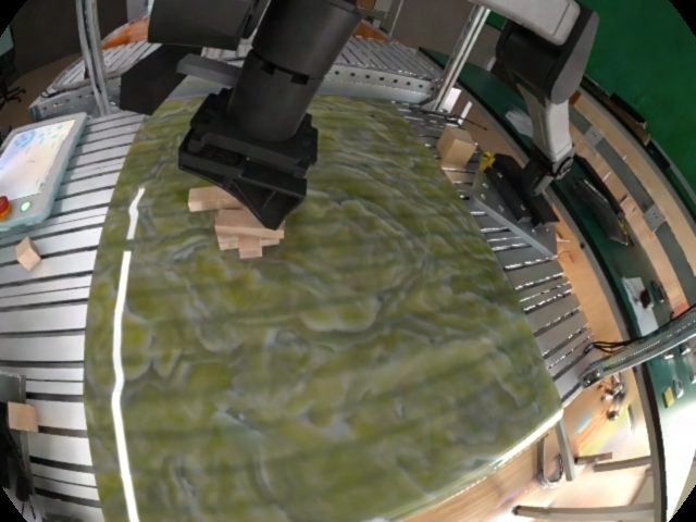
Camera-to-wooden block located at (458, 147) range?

52.1 centimeters

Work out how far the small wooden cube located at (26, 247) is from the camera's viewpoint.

21.4 centimeters

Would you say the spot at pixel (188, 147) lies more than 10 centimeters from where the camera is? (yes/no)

yes

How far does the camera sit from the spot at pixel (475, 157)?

61.4 centimeters

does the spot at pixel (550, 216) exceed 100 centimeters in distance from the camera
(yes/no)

no

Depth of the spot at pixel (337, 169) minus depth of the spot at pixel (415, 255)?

6.2 centimeters

